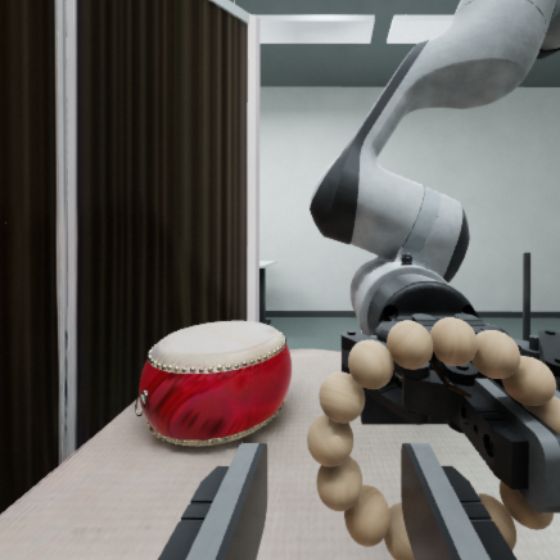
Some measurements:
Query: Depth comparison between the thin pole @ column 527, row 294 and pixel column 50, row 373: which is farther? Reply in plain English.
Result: The farther one is the thin pole @ column 527, row 294.
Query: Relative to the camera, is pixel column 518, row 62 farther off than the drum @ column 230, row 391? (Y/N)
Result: N
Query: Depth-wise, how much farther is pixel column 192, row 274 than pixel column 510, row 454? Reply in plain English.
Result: Looks like 34.1 inches.
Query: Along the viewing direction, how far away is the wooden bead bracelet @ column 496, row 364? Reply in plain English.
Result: About 3.3 inches from the camera.
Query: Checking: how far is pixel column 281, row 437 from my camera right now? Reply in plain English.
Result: Roughly 18.9 inches from the viewpoint.
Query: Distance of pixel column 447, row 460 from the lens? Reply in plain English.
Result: Around 15.6 inches.
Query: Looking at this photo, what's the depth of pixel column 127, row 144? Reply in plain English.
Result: Looks like 31.5 inches.
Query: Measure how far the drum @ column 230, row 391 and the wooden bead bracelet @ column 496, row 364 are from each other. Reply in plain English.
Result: roughly 15.7 inches
